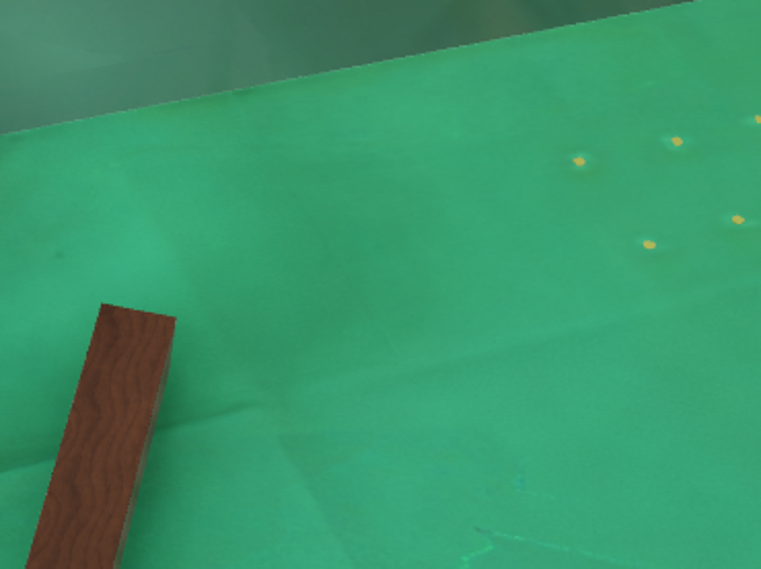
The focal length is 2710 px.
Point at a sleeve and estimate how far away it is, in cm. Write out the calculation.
Pixel: (77, 547)
Edge pixels: (45, 494), (131, 515)
Size in the image = sqrt((131 - 45)^2 + (515 - 494)^2) = 89 px
Physical size: about 4.8 cm
Distance = focal length * physical size / size in the image = 2710 * 4.8 / 89 = 146.2 cm
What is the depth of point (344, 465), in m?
1.463
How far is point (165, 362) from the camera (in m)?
1.456
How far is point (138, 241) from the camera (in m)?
1.586
